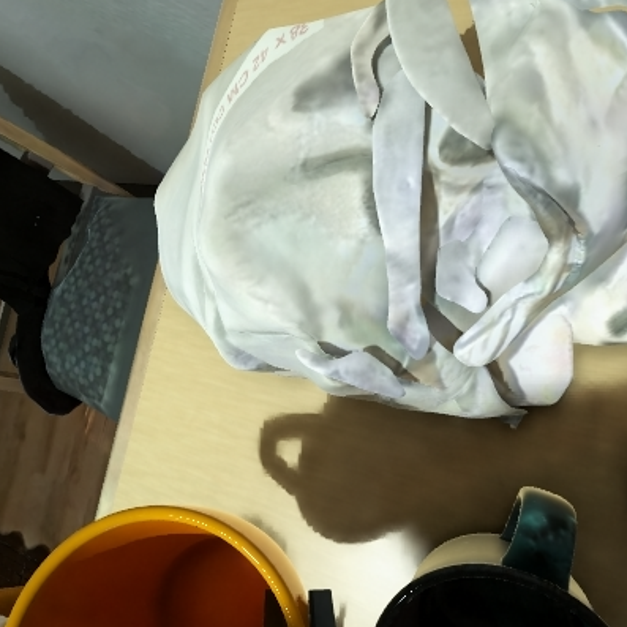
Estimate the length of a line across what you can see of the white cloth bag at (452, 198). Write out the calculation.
Physical size ≈ 21.6 cm
Endpoints: (327, 18), (573, 370)
Size in the image = √((573 − 327)² + (370 − 18)²) = 429 px
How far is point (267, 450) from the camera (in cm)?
32.6
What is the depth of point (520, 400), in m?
0.253
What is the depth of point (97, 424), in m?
1.421
